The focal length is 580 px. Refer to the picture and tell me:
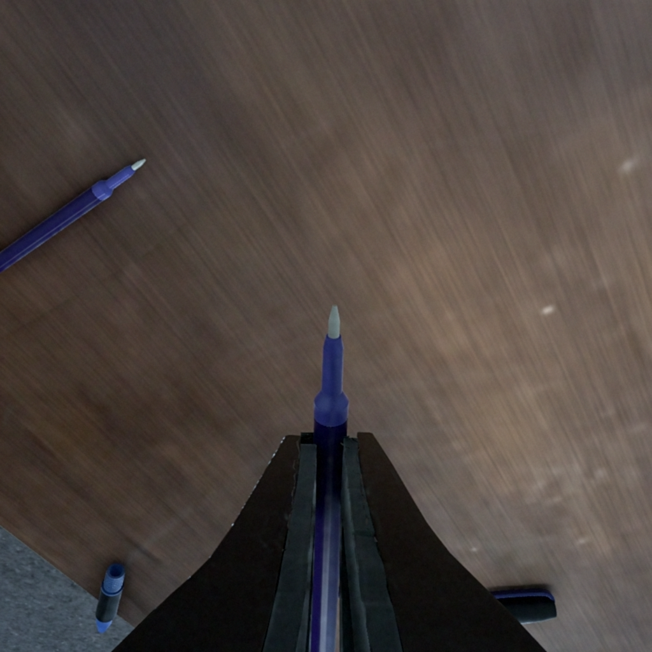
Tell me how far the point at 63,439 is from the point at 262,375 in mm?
93

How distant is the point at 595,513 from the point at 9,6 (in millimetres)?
294

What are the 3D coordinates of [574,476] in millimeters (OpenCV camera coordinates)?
(109, 66, 256)

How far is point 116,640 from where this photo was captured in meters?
1.68

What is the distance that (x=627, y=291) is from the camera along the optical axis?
0.21 metres

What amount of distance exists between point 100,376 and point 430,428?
0.439ft

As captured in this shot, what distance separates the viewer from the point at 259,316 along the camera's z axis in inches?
8.39

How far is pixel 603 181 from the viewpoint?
7.27 inches

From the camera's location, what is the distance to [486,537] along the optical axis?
10.95 inches

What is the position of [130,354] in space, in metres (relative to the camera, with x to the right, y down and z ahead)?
(-0.075, 0.011, 0.223)

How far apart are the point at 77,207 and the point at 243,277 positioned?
0.188ft

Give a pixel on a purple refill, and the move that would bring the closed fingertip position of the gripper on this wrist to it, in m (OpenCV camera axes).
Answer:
(59,221), offset (-0.087, -0.057, 0.089)

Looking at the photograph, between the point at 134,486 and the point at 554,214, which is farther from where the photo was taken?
the point at 134,486

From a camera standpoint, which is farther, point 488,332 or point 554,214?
point 488,332

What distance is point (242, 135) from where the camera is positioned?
0.18 m

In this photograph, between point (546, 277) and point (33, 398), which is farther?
point (33, 398)

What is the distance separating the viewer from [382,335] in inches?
8.54

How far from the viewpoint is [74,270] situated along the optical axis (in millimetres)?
204
